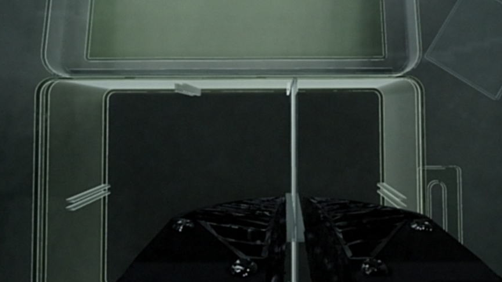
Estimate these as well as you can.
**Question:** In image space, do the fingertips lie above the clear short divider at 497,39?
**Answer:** no

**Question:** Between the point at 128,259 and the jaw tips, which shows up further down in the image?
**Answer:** the point at 128,259

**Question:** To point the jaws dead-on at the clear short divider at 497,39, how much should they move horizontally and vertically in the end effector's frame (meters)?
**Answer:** right by 0.118, then up by 0.079

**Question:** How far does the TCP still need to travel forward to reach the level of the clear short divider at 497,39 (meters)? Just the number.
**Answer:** 0.053

